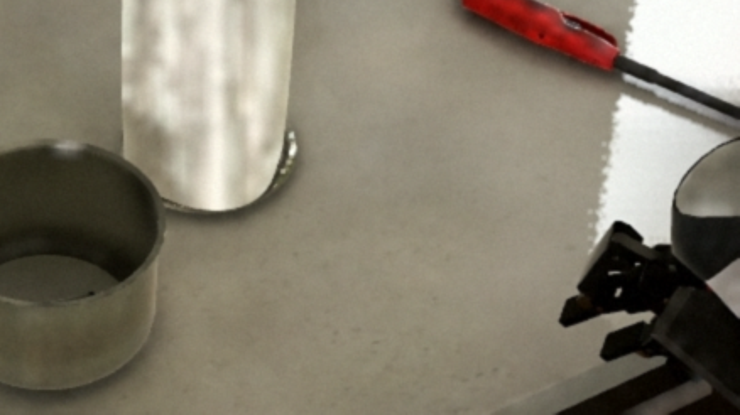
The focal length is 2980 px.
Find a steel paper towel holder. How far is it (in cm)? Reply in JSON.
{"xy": [286, 159], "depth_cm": 232.4}
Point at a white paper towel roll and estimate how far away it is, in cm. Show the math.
Location: (225, 49)
Edge pixels: (121, 7), (295, 13)
Apparent size = √((295 - 121)² + (13 - 7)²) = 174 px
Actual size ≈ 13.0 cm
Depth = focal length · actual size / apparent size = 2980 · 13.0 / 174 = 222.6 cm
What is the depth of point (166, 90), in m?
2.224
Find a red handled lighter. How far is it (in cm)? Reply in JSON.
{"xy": [561, 36], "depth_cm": 242.3}
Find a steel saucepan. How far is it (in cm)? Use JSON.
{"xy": [75, 233], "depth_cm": 225.5}
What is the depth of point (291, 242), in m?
2.271
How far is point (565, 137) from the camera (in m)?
2.361
